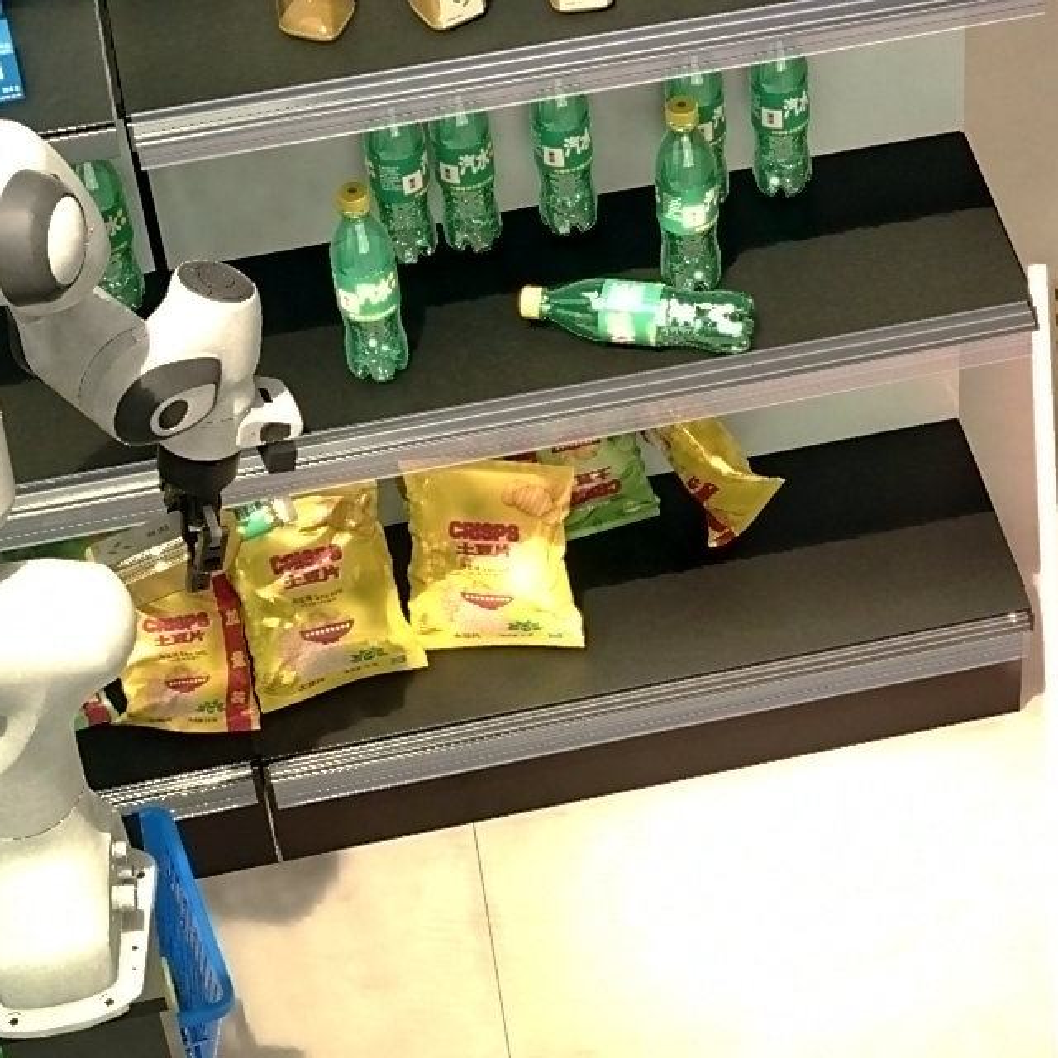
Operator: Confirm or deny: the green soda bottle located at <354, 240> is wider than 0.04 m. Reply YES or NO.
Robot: YES
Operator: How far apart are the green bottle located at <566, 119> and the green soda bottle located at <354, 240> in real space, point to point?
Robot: about 0.28 m
